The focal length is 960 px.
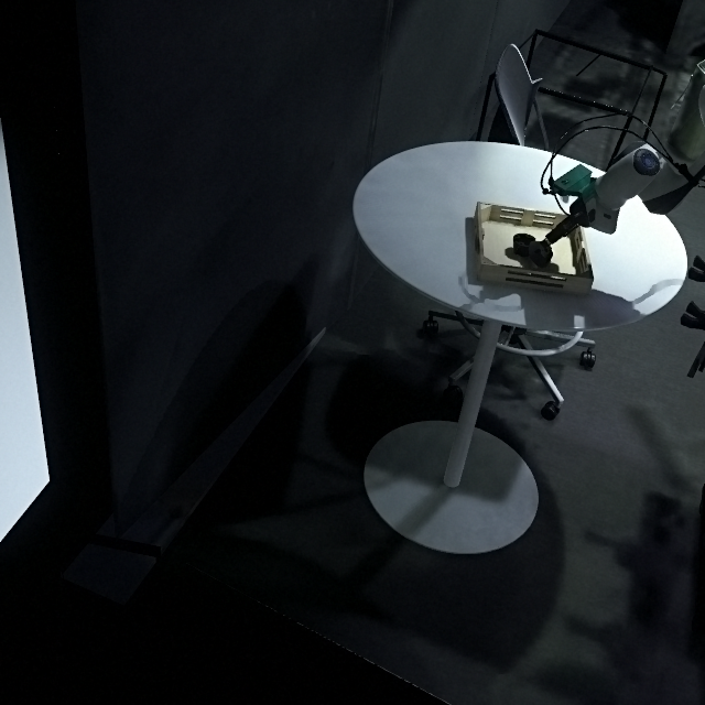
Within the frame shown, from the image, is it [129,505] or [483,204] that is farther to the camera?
[129,505]

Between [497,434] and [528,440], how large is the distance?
4.49 inches

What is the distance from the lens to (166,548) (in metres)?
2.98

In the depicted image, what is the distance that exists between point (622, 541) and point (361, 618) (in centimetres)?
95.1

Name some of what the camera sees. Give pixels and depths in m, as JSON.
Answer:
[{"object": "chair", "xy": [509, 94], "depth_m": 3.118}]

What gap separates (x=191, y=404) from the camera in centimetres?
303.1

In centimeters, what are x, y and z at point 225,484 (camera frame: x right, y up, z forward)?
(-42.3, -43.8, 320.2)

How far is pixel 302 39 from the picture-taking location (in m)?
2.75

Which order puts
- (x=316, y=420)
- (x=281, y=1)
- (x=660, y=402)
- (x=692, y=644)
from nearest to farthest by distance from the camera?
(x=281, y=1), (x=692, y=644), (x=316, y=420), (x=660, y=402)

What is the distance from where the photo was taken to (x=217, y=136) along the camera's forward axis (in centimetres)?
254.1

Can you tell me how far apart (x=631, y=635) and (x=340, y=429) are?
3.909ft

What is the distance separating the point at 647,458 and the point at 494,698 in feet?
3.97

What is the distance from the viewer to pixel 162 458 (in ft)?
9.84

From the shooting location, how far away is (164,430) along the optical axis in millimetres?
2936

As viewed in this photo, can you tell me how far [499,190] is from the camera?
2.75 meters

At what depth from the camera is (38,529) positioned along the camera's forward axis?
9.646ft

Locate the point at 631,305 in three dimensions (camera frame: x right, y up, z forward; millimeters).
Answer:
(691, 116, 2381)

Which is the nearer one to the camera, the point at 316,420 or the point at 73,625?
the point at 73,625
